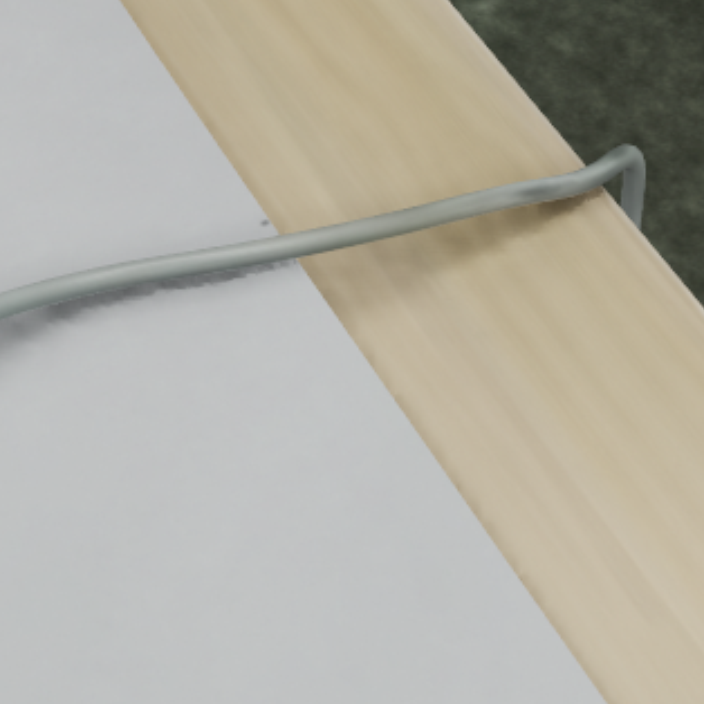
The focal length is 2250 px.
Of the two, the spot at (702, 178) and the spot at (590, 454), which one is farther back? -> the spot at (702, 178)
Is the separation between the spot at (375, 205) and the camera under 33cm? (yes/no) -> no
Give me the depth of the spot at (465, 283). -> 65.8cm
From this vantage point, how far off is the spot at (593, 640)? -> 58.8cm
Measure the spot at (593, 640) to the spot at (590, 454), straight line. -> 5.8cm
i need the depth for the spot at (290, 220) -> 67.1cm
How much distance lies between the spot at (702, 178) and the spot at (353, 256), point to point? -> 87.4cm
